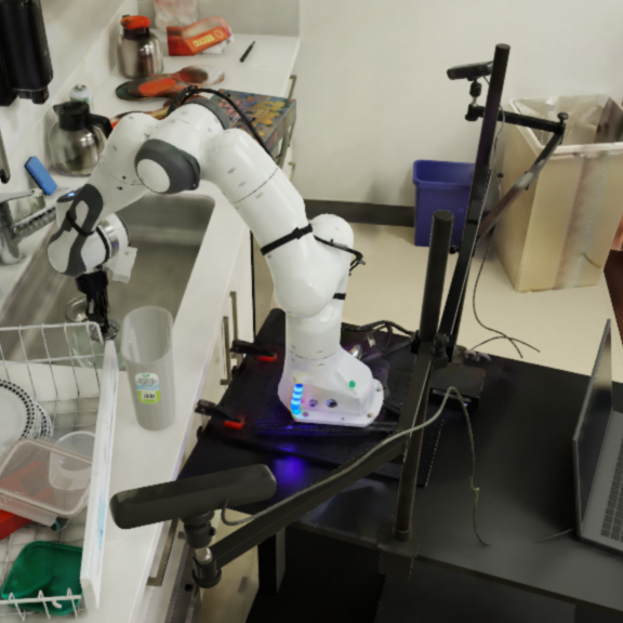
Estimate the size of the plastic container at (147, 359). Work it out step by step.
Real size ≈ 25.1 cm
Edge pixels: (145, 306), (149, 430)
Apparent size = sqrt((149 - 145)^2 + (430 - 306)^2) = 124 px
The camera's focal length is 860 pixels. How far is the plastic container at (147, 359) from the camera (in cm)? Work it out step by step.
Depth = focal length * real size / apparent size = 860 * 25.1 / 124 = 174.1 cm
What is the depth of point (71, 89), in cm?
256.5
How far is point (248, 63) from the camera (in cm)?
312.1
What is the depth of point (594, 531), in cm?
160.9
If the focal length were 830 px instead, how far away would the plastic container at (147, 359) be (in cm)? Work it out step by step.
Depth = focal length * real size / apparent size = 830 * 25.1 / 124 = 168.0 cm
